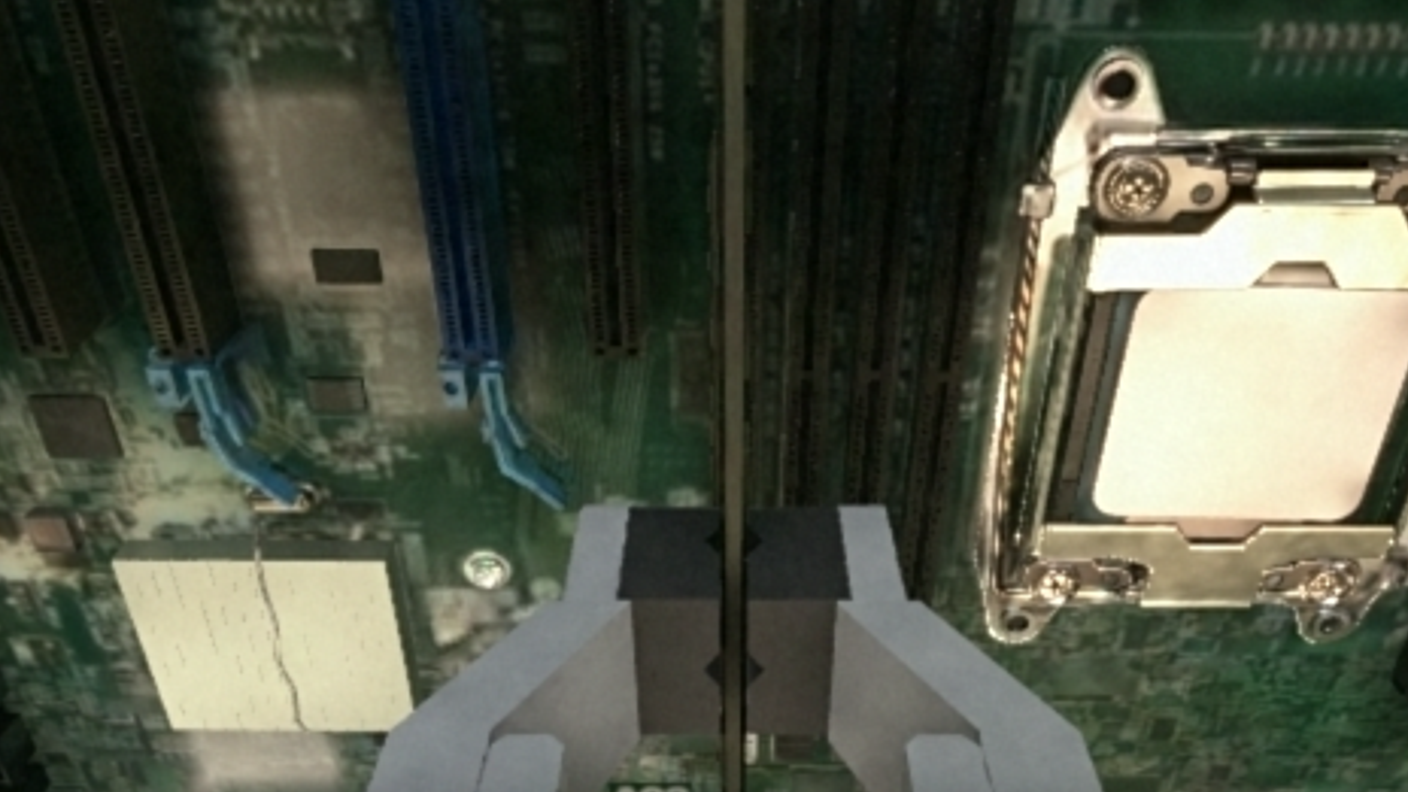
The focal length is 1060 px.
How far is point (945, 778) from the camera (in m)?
0.078
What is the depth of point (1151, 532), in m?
0.172
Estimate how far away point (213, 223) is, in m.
0.152
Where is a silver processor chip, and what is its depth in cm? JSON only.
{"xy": [1303, 420], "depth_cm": 16.2}
